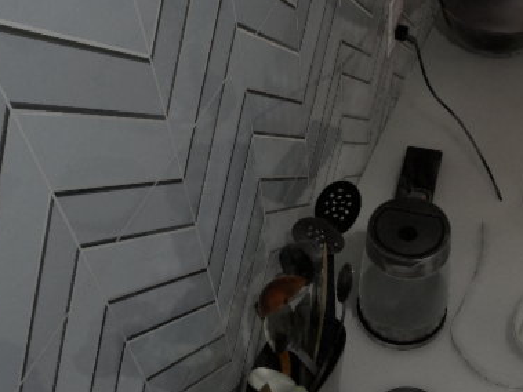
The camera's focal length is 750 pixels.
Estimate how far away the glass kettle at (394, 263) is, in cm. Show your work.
True size ~ 13.7 cm
Opposite edges: (361, 262), (451, 266)
Size in pixels = sqrt((451 - 361)**2 + (266 - 262)**2) = 90 px
Distance from the camera = focal length * true size / size in pixels = 750 * 13.7 / 90 = 114.2 cm
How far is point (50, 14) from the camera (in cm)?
48.5
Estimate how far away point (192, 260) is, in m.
0.813
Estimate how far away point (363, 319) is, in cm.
127.5
